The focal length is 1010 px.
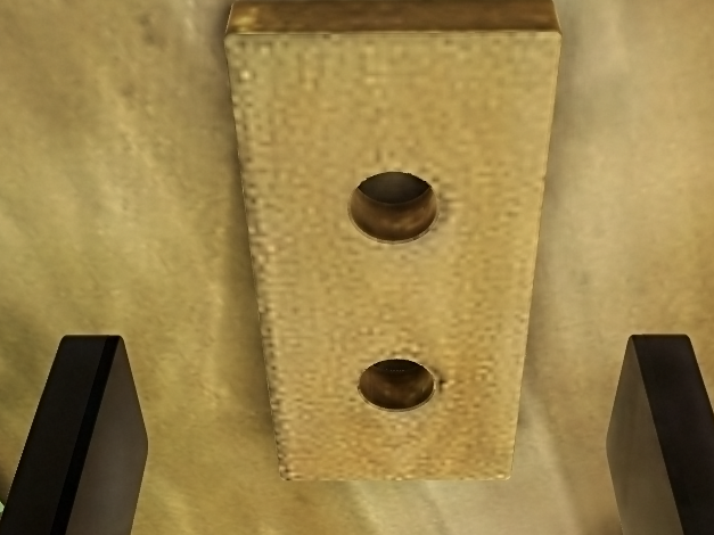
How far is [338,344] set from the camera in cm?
15.8

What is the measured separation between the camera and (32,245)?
0.521 feet

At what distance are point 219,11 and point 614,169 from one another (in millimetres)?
60

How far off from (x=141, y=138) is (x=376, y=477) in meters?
0.075

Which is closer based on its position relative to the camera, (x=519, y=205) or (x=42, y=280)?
(x=519, y=205)

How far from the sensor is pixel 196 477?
197 millimetres

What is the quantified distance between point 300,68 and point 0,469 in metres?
0.114

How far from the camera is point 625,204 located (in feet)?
0.495

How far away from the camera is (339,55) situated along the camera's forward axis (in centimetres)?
12.5

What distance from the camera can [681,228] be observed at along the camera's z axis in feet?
0.504

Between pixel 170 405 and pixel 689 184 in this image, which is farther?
pixel 170 405

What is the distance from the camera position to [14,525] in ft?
0.320

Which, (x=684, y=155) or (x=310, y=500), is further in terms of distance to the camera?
(x=310, y=500)

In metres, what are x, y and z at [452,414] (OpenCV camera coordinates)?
(0.016, 0.025, 0.169)

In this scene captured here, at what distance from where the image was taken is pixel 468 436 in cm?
17.2

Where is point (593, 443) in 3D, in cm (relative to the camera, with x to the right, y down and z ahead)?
(4.4, 3.3, 18.8)

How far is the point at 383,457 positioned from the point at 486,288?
0.141ft

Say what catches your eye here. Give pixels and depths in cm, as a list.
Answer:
- wooden block (495, 107): 12.9 cm
